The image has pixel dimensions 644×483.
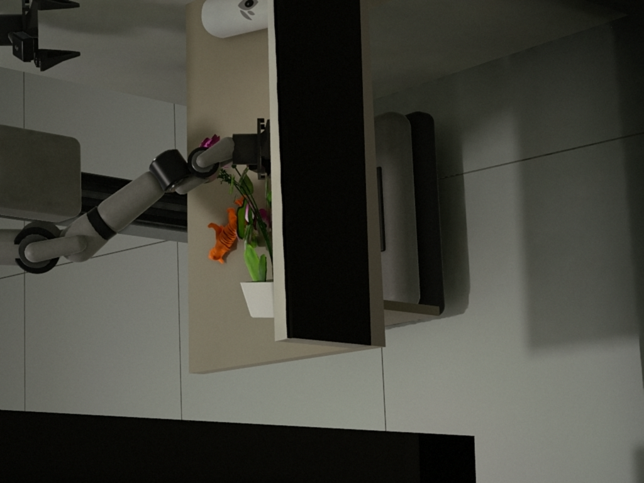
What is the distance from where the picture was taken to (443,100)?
3.90 metres

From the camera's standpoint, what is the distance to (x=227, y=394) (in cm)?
437.5

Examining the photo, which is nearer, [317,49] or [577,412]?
[317,49]

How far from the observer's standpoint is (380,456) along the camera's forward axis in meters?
2.76

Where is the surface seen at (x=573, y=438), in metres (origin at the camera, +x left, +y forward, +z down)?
(-0.543, 3.495, 0.425)

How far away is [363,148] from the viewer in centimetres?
290.7

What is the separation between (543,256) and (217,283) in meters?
0.82

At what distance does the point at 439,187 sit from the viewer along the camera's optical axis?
3.88 meters

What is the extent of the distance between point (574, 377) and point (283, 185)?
1033 mm

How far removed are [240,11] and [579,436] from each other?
3.852 feet

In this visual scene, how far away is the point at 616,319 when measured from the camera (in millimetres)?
3447

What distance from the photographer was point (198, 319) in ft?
10.54

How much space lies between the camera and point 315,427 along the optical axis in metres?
2.67

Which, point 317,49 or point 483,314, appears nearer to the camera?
point 317,49

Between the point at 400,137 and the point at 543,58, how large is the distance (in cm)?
37.2

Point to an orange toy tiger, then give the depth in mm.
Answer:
(219,249), 3146 mm

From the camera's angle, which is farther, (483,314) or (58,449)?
(483,314)

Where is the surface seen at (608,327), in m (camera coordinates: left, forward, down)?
(-0.612, 3.460, 0.185)
